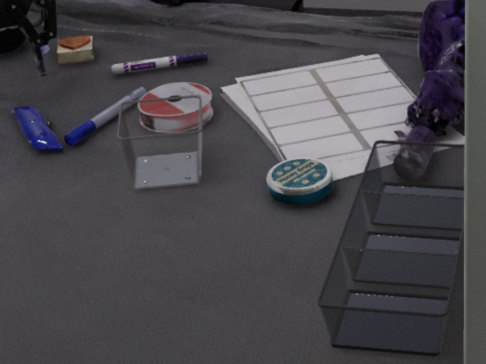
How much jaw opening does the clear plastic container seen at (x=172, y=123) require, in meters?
0.10 metres
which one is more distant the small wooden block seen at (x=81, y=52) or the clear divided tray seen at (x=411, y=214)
The small wooden block
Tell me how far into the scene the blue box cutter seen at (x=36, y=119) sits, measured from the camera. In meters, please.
1.63 metres
